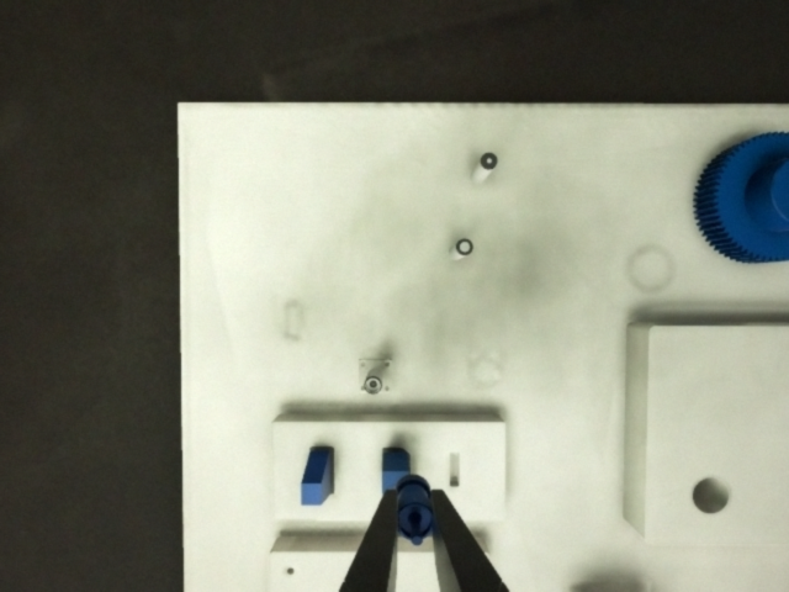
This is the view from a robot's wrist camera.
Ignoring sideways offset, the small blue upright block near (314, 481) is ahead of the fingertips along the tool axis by two centimetres.
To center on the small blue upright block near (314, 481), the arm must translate left.
